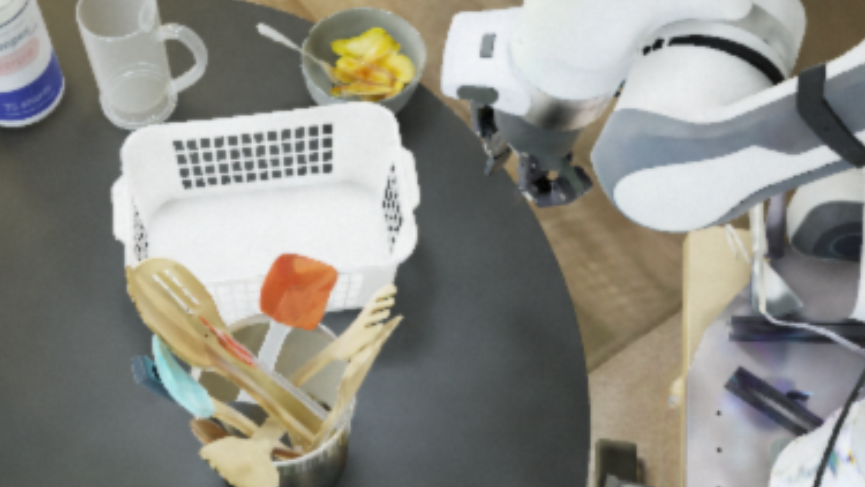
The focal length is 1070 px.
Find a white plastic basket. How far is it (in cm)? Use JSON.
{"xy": [333, 211], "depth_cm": 117.1}
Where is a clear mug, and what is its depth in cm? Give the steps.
Location: (134, 24)
Edges: (90, 64), (195, 33)
Size in pixels = sqrt((195 - 90)^2 + (64 - 33)^2) = 109 px
Actual size: about 12.0 cm
Distance = focal length * actual size / size in pixels = 1070 * 12.0 / 109 = 117.8 cm
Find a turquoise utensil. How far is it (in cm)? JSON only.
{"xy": [197, 402], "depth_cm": 84.3}
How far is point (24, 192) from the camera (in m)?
1.203
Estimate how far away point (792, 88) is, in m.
0.585
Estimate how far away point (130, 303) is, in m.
1.135
